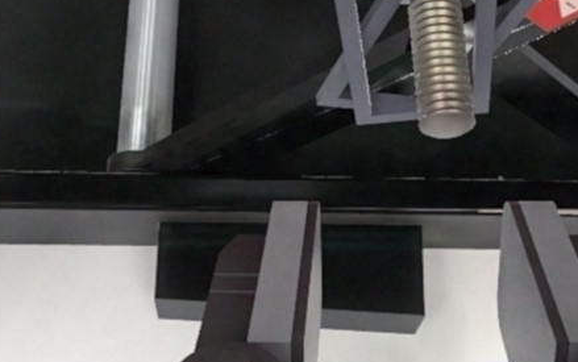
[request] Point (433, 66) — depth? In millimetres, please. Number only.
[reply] 129
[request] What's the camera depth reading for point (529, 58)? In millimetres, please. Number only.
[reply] 391
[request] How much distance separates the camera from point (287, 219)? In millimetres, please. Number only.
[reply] 144
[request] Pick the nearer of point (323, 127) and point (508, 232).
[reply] point (508, 232)
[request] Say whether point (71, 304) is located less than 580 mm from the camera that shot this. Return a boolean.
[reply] True
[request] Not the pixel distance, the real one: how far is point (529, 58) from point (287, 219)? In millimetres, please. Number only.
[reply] 269
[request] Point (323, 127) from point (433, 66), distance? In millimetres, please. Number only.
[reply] 286
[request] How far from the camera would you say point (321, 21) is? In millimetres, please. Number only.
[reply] 518
